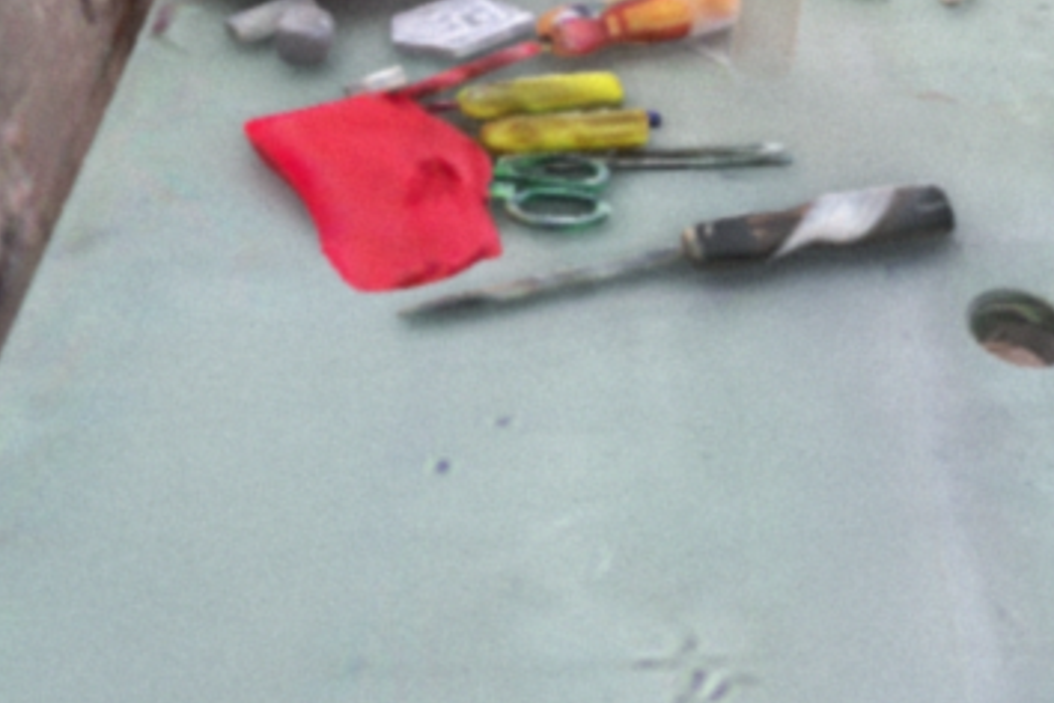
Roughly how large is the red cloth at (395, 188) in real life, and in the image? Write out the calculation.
True size ≈ 8.5 cm
Opposite edges: (310, 208), (493, 167)
Size in pixels = √((493 − 310)² + (208 − 167)²) = 188 px
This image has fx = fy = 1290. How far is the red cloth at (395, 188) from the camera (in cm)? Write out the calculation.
Depth = focal length × true size ÷ size in pixels = 1290 × 8.5 ÷ 188 = 58.3 cm
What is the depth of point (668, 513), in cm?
45.6
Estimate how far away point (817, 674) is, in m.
0.409
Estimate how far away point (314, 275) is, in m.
0.550
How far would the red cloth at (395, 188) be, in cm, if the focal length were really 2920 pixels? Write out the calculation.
Depth = focal length × true size ÷ size in pixels = 2920 × 8.5 ÷ 188 = 132.0 cm
